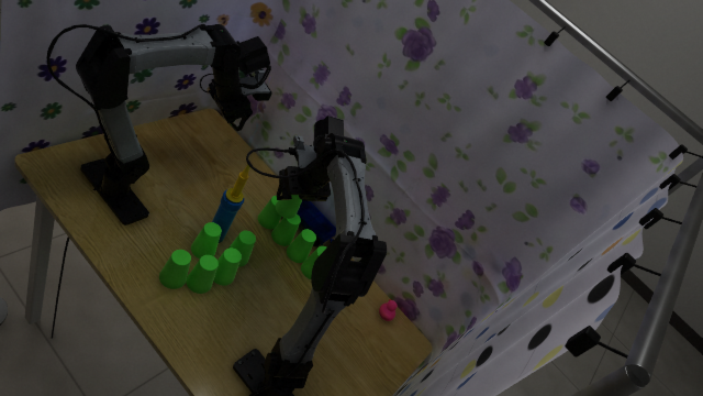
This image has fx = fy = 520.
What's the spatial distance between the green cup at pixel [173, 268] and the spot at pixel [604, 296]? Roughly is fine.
0.9 meters
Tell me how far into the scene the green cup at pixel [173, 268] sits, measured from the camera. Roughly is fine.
1.2 meters
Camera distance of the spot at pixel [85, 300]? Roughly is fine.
1.8 meters
